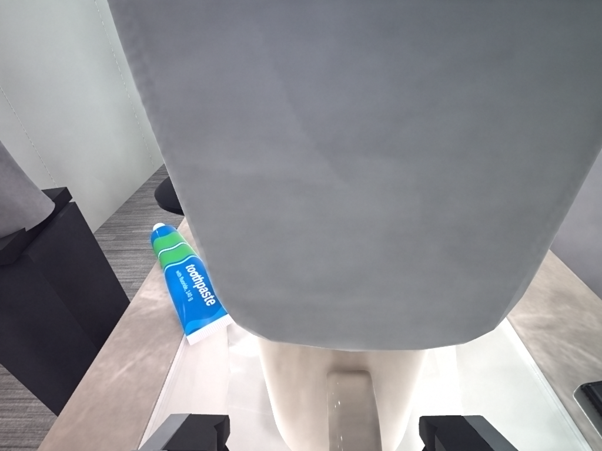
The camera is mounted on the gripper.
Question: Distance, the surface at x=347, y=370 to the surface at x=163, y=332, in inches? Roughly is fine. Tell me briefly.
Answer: I get 11 inches.

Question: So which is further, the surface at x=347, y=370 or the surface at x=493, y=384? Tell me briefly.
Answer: the surface at x=493, y=384

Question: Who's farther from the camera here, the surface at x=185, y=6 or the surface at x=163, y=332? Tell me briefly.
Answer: My answer is the surface at x=163, y=332.

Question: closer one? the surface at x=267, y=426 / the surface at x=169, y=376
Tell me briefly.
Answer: The surface at x=169, y=376 sits closer.

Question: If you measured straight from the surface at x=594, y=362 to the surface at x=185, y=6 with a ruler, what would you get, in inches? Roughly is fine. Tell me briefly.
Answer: approx 14 inches

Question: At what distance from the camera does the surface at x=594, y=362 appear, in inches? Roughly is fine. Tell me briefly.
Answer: Roughly 10 inches.

